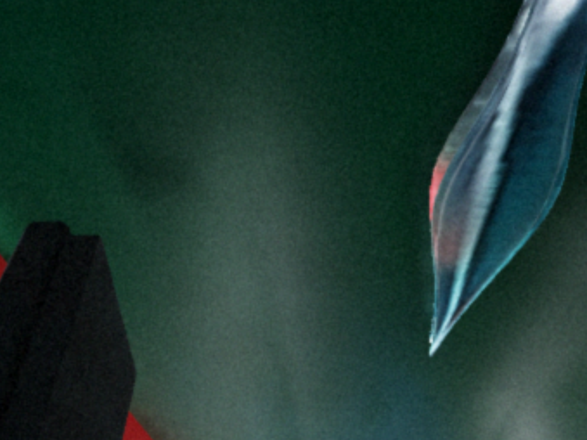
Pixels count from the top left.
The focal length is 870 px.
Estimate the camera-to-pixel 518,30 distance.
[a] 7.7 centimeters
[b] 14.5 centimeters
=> [a] 7.7 centimeters
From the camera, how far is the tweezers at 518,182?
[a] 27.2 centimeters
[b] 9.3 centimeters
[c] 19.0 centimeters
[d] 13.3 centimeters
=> [b] 9.3 centimeters
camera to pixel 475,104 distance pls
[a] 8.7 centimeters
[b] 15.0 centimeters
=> [a] 8.7 centimeters
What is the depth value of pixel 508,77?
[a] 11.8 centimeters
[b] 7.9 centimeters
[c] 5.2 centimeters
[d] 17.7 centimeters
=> [b] 7.9 centimeters
